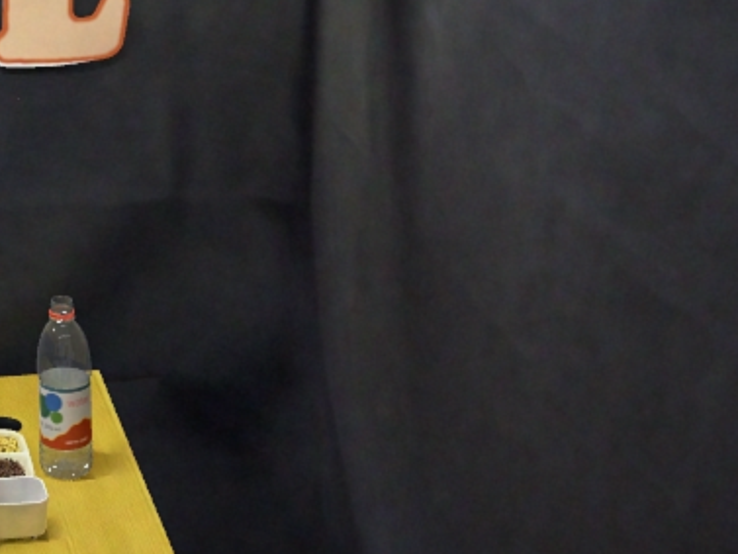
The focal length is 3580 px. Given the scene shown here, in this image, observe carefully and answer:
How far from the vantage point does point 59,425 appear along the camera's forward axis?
4.274 m

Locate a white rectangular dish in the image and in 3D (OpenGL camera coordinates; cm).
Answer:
(8, 496), at (-42.3, -25.7, -420.5)

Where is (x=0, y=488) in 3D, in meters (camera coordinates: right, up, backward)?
(-0.431, -0.248, -4.198)

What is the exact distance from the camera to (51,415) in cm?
427.3

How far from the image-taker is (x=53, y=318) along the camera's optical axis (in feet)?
13.921

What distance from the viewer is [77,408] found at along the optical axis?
4.270 meters

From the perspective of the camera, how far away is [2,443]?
4.358 meters

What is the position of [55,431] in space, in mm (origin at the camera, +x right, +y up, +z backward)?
(-374, -185, -4278)

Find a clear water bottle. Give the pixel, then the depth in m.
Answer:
(63, 398), 4.261 m

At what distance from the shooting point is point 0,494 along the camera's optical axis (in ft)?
13.783

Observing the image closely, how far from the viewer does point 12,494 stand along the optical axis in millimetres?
4205

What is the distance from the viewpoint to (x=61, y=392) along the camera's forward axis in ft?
13.970
